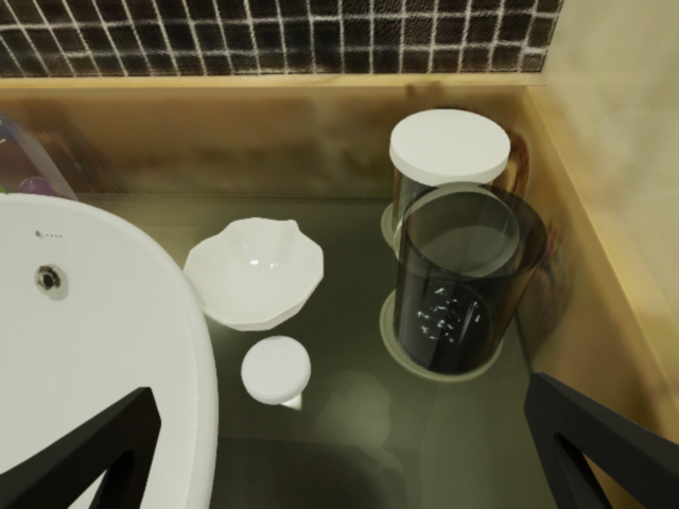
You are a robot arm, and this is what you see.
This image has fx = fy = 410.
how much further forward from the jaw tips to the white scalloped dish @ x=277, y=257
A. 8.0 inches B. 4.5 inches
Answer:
A.
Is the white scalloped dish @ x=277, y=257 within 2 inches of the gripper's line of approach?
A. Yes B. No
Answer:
B.
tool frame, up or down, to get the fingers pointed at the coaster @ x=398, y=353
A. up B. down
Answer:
B.
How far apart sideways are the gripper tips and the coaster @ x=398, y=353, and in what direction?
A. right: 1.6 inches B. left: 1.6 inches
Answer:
A.
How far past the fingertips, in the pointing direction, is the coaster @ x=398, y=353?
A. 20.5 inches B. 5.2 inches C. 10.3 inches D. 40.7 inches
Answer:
B.
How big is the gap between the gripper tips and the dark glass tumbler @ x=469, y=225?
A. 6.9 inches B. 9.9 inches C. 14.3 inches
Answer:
A.
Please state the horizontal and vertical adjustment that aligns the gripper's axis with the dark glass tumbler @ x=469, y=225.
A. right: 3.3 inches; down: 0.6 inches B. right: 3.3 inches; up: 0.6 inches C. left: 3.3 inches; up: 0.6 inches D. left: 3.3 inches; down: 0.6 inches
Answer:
A.
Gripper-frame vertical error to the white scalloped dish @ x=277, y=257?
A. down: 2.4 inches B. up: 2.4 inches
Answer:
A.
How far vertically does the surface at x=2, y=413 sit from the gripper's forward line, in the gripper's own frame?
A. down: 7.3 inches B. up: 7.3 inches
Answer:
A.
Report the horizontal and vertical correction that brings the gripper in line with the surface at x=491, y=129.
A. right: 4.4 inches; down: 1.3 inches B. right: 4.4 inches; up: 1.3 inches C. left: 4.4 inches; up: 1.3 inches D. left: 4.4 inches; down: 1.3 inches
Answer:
B.
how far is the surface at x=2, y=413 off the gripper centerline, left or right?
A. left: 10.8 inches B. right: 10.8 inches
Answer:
A.
